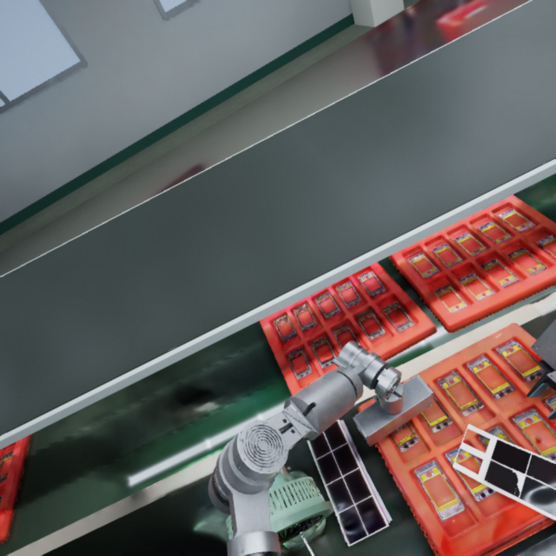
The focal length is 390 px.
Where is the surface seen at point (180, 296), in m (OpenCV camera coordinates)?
(-0.181, 0.035, 0.718)

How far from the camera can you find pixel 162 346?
25.57 inches

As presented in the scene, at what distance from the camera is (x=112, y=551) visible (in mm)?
958

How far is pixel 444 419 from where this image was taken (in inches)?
33.00

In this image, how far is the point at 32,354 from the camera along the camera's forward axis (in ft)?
2.516

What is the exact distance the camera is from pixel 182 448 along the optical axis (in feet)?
3.560

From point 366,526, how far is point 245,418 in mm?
412

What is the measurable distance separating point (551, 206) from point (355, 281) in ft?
2.042

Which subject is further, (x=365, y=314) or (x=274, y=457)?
(x=365, y=314)

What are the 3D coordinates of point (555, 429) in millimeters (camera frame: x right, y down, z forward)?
(538, 294, 752)

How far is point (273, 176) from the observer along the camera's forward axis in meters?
0.877

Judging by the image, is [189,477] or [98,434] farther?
[98,434]

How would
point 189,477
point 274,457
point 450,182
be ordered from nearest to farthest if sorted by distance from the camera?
point 274,457
point 450,182
point 189,477

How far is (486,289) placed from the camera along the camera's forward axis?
1.049 m

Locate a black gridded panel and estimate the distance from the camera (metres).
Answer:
(347,479), 0.855 metres

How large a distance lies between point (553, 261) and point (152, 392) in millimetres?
1227

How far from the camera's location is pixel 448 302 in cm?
106.4

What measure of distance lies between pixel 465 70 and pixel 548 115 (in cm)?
27.7

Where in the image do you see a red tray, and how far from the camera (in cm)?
(485,537), 67.8 cm
